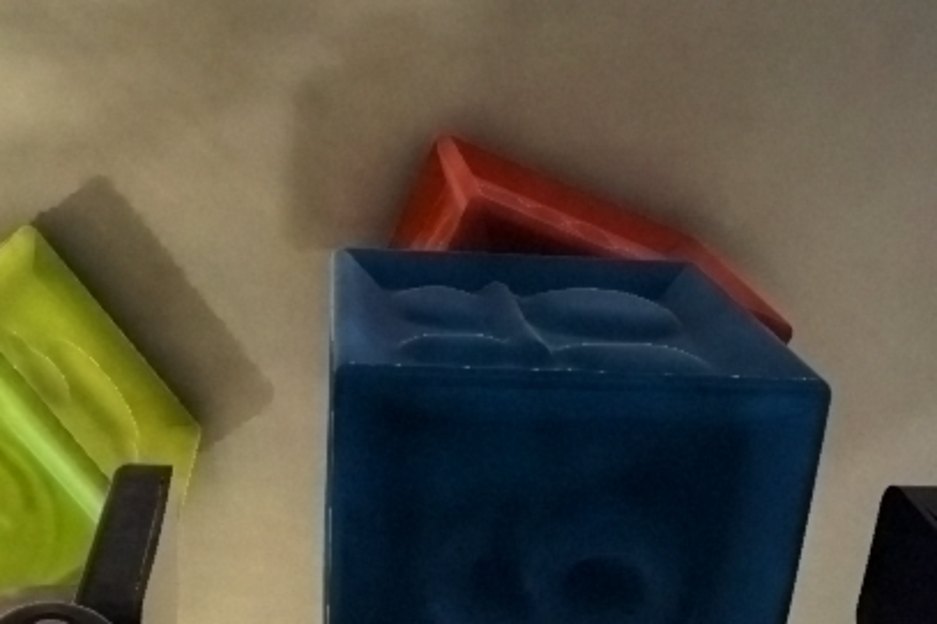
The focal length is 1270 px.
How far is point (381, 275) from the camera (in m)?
0.185
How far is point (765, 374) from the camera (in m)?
0.148
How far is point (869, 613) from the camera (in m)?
0.159
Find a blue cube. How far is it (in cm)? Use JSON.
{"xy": [585, 549], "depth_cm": 14.9}
